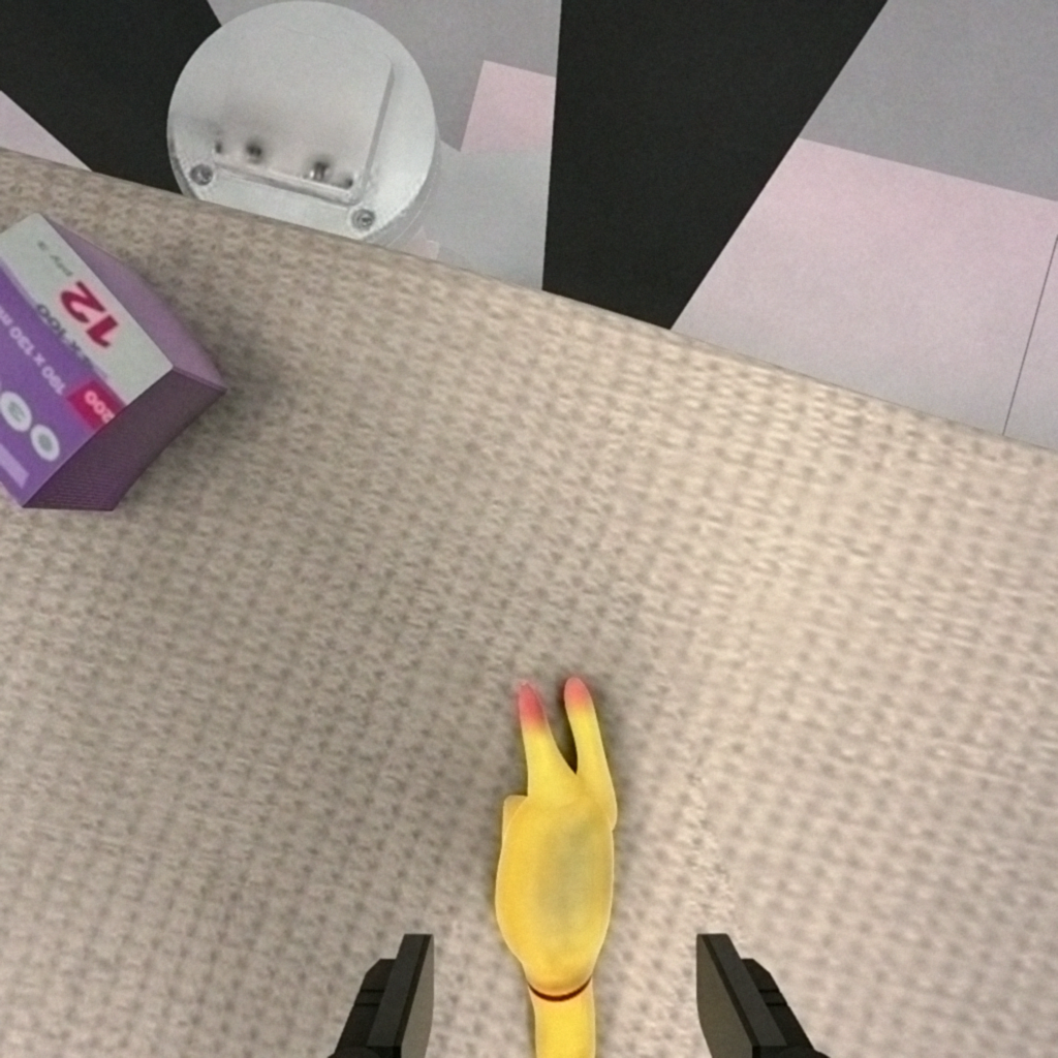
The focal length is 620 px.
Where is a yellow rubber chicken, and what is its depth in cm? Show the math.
Location: (578, 869)
Edge pixels: (499, 864), (613, 871)
Size in pixels = √((613 − 499)² + (871 − 864)²) = 114 px
Physical size ≈ 3.8 cm
Distance from the camera = focal length × physical size / size in pixels = 620 × 3.8 / 114 = 20.7 cm
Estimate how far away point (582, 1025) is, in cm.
21.2
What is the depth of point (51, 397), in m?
0.195
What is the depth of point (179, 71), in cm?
56.0
